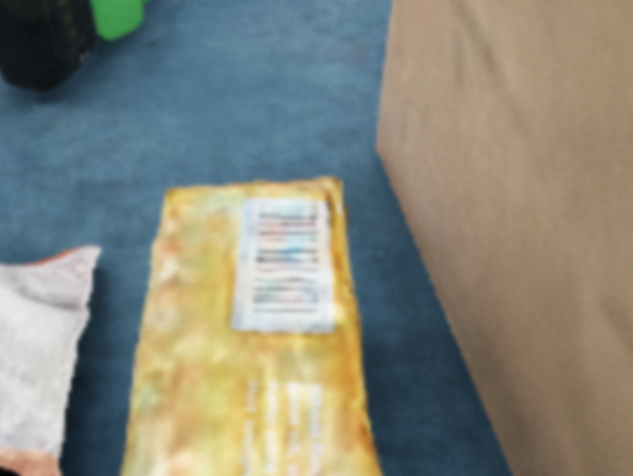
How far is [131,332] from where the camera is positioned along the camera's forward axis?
9.79 inches

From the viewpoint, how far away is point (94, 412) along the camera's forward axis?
230 millimetres

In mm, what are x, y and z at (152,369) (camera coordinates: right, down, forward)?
(-33, 25, 145)

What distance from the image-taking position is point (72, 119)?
0.321m

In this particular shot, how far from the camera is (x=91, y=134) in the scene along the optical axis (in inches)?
12.37

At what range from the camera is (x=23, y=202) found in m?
0.287

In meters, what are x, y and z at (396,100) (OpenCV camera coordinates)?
(0.029, -0.051, 0.264)

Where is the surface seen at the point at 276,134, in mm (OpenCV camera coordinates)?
(-18, -46, 314)

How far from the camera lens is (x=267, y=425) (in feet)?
0.453

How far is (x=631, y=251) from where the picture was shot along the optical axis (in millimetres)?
128

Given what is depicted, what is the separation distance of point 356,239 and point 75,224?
10.9 centimetres

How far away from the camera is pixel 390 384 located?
9.35 inches

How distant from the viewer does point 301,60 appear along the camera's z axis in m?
0.350
